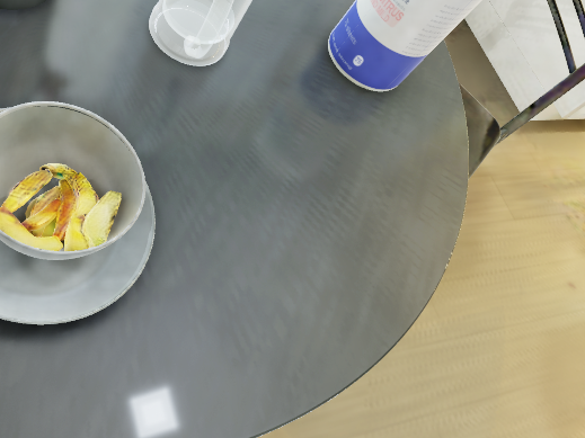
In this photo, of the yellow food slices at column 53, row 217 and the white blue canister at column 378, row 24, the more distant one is the white blue canister.
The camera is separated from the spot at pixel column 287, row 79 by 0.741 m.
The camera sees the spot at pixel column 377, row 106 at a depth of 0.793 m.
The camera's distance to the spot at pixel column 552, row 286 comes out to 2.005 m.
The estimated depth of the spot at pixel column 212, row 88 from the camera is 0.677 m.
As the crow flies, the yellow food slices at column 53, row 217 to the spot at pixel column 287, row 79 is 0.360 m.
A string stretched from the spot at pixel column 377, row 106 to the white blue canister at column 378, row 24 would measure 0.103 m.
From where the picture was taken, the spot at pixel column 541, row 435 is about 1.712 m away.
